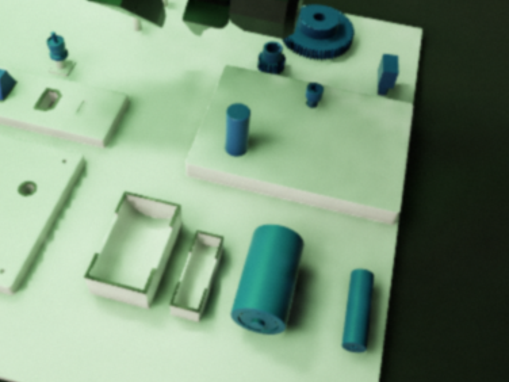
The thick blue cylinder at (266, 277): how wide?
Around 0.032 m
Determine the length of the thick blue cylinder at (266, 277).
Around 0.064 m
Which of the small blue gear at (271, 53) and the thin blue cylinder at (360, 277) is the camera farther from?
The small blue gear
Which sits closer to the camera, the thick blue cylinder at (266, 277) or the blue block at (391, 68), in this frame?
The thick blue cylinder
